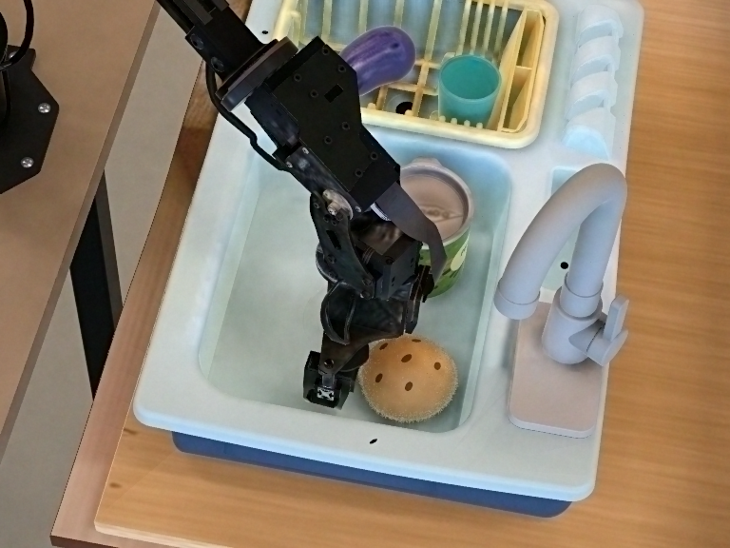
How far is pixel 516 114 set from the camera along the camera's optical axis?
1.05 m

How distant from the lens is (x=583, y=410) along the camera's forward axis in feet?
2.95

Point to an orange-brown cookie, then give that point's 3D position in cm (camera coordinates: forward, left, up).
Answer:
(407, 375), at (94.6, -2.5, -6.0)

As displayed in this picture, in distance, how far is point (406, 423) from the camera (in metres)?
0.96

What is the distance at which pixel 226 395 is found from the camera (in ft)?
2.96

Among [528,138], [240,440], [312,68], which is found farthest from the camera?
[528,138]

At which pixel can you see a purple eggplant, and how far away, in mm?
(377, 62), 1069 mm

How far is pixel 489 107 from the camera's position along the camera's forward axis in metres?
1.02

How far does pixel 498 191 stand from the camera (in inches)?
40.26

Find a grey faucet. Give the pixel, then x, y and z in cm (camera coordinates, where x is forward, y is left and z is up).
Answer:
(593, 204), at (76.6, -11.0, 3.3)

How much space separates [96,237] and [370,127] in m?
0.49

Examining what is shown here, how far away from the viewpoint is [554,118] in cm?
103.2

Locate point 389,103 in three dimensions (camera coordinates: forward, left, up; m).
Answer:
(1.105, -0.017, 0.118)

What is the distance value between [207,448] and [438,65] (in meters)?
0.33

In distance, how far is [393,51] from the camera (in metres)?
1.07

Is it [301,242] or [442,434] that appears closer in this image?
[442,434]

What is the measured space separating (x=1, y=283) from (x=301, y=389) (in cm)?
22.9

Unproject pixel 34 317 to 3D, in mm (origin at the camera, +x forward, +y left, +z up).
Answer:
(1046, 216, -28)

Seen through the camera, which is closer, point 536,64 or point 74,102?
point 536,64

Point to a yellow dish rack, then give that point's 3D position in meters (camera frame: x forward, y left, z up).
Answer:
[528, 22], at (1.086, -0.111, 0.171)

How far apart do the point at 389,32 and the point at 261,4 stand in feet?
0.29
